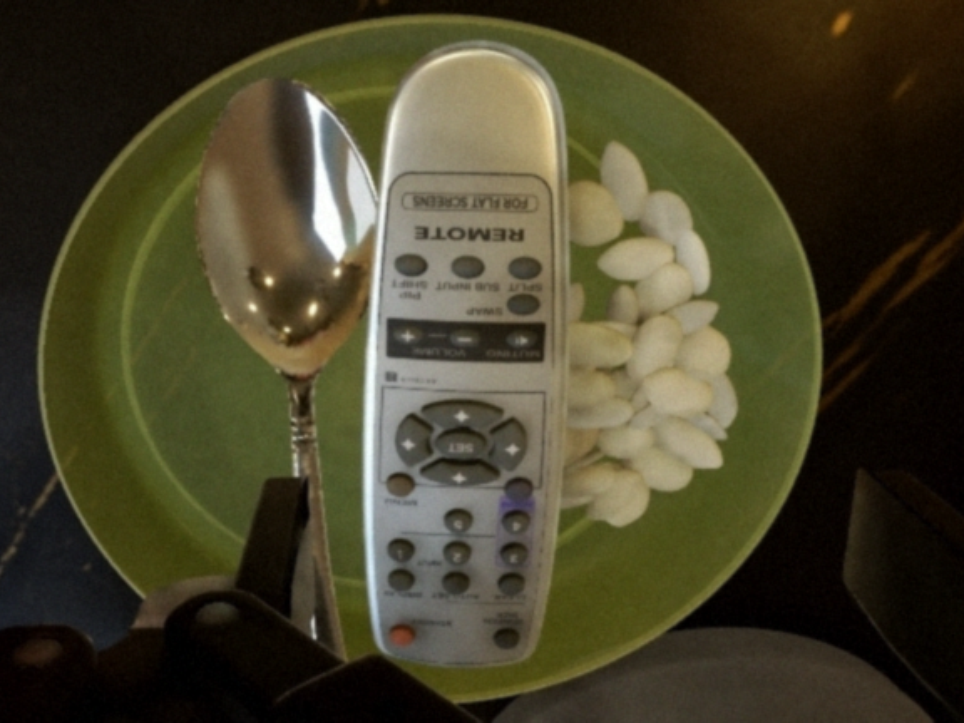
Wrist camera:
The gripper-frame vertical offset from the gripper line to the pumpkin seed at [621, 164] comes out to 1.8 in up.
Measured at the fingertips, my distance to the silver remote controller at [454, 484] is 2.7 in.
In the pointing direction, the distance still to close between the jaws and the pumpkin seed at [621, 164] is 3.0 in.
Relative to my fingers, the pumpkin seed at [621, 164] is on my right.
